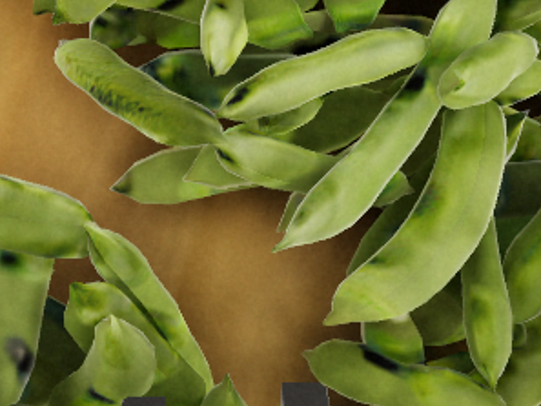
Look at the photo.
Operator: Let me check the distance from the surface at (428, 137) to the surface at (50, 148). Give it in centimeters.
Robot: 9.1
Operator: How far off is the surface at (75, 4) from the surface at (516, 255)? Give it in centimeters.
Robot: 10.5
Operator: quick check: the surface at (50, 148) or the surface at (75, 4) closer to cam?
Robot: surface at (75, 4)
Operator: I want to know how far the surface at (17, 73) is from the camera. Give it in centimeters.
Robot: 18.7
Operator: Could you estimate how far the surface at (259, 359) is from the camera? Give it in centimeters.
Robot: 17.4
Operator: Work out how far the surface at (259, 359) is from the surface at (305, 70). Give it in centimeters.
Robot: 7.0
